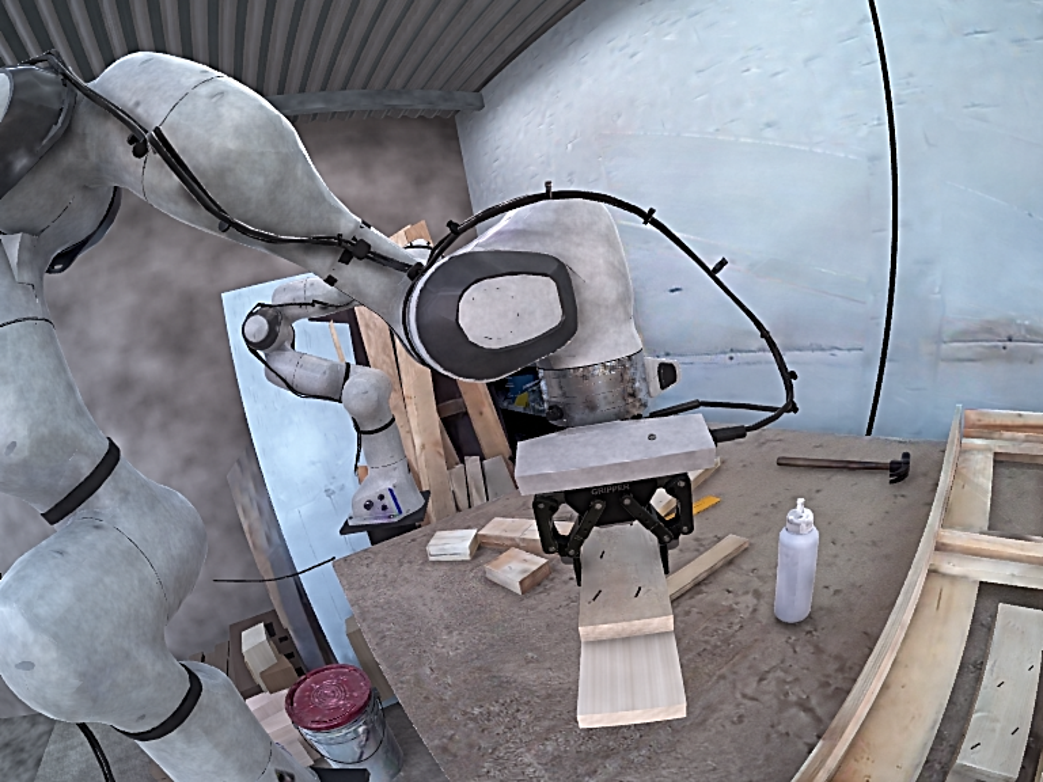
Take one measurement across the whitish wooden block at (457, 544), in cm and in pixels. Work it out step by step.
Real span ≈ 11.3 cm
Opposite edges: (426, 547), (479, 543)
Span in pixels = √((479 - 426)² + (547 - 543)²) = 53 px
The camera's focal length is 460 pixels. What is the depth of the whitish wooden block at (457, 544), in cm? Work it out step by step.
Depth = focal length × real span / span in pixels = 460 × 11.3 / 53 = 98.1 cm
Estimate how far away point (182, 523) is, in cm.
29.3
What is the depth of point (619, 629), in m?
0.324
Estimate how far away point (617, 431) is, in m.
0.307
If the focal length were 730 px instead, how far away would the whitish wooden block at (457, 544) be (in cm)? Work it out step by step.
Depth = focal length × real span / span in pixels = 730 × 11.3 / 53 = 155.6 cm
